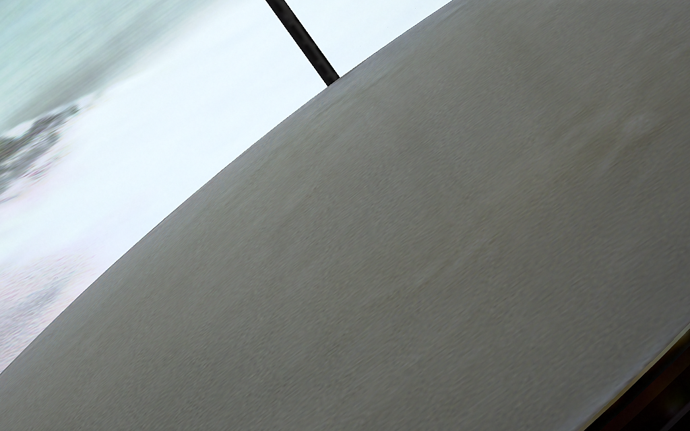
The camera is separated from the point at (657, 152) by 63 centimeters.
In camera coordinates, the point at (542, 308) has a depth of 60 centimeters.
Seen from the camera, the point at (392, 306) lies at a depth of 66 centimeters.
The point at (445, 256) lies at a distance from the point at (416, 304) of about 2 centimeters.
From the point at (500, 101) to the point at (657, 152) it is 11 centimeters.
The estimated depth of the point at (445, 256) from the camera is 67 centimeters.
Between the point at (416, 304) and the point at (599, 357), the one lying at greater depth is the point at (416, 304).
